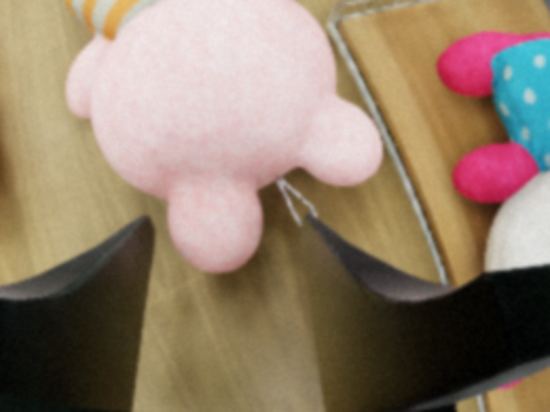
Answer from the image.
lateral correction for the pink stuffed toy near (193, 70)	left by 9mm
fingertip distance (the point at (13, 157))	142mm
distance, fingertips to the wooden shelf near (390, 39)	141mm
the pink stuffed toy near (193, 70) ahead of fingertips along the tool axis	26mm
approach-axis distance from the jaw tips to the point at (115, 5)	79mm
